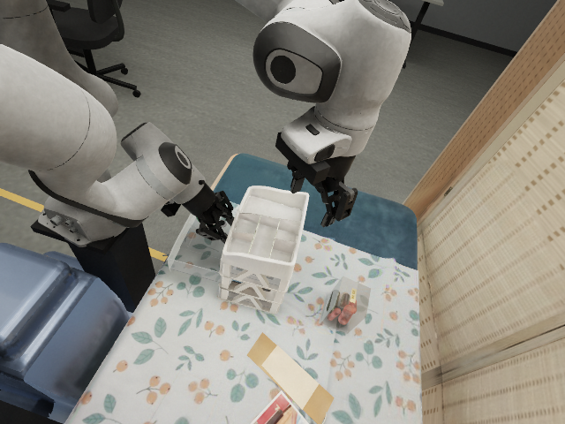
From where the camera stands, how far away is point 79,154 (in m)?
0.346

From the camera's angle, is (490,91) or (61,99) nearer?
(61,99)

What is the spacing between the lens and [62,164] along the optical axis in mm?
342

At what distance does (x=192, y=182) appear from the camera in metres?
0.687

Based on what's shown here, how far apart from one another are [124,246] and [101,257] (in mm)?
65

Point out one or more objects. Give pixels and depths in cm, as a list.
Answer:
- clear box (342, 301): 74.0 cm
- bookmark (274, 366): 72.8 cm
- white drawer organizer (262, 218): 73.2 cm

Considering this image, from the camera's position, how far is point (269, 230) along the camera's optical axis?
29.30 inches

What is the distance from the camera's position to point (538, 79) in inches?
32.62

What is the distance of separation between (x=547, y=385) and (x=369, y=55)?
0.812m

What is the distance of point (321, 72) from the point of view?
1.173ft

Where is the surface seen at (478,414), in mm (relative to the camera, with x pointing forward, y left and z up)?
(835, -521, -540)

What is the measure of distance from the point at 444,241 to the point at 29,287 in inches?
47.26

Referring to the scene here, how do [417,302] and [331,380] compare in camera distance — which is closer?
[331,380]

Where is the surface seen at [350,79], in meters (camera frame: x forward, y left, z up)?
(0.364, -0.078, 0.153)

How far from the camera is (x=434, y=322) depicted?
3.644ft

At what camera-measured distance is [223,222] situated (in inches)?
34.42

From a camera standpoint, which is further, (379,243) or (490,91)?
(490,91)

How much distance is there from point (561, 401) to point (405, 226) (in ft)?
1.924
